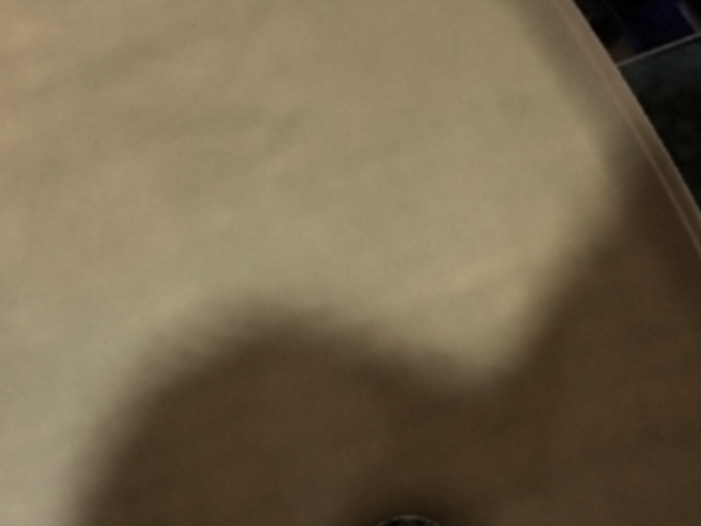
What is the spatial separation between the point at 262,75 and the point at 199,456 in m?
0.095

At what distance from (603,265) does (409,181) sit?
5.1 centimetres

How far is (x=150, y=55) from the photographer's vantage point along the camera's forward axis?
184 millimetres

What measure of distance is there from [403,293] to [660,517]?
8.1 centimetres

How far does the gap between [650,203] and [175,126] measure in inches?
4.71

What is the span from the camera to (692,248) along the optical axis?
167mm

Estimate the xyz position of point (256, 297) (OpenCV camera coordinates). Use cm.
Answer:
(-2.2, 0.8, 16.8)

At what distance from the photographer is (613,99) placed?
0.582 feet

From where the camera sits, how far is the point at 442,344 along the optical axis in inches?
6.44

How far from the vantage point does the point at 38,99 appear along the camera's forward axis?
0.183 metres

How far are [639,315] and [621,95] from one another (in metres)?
0.059

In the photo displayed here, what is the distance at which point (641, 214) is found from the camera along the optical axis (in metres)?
0.170

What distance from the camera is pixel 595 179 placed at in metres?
0.172

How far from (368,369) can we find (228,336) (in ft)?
0.108

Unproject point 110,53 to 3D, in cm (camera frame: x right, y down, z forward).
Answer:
(-6.4, -5.8, 18.5)

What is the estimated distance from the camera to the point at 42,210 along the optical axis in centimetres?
17.5

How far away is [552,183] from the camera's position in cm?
17.2

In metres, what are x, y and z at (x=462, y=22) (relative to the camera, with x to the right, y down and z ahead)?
(0.029, -0.064, 0.183)
